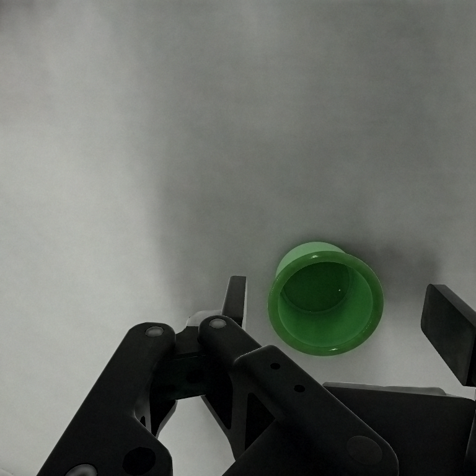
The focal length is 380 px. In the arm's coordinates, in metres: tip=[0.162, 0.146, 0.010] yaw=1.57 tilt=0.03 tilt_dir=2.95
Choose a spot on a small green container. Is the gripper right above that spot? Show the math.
Small green container: pixel (343, 319)
Going straight down, the gripper lands at: (316, 259)
Error right in the image ≈ 0.015 m
Error up in the image ≈ -0.029 m
Image right, in the arm's axes = (cos(yaw), sin(yaw)) = (cos(1.57), sin(1.57)) = (0.001, 1.000)
Image up, in the arm's axes = (-sin(yaw), cos(yaw)) = (-1.000, 0.001)
Move = error right × image right + error up × image up = 0.015 × (0.001, 1.000) + (-0.029) × (-1.000, 0.001) = (0.029, 0.015) m
Goal = tip + move = (0.162, 0.146) + (0.029, 0.015) = (0.191, 0.161) m
Length of the move = √(0.029² + 0.015²) = 0.033 m
Lined up (within 0.02 m)? 0.033 ≥ 0.02, so no
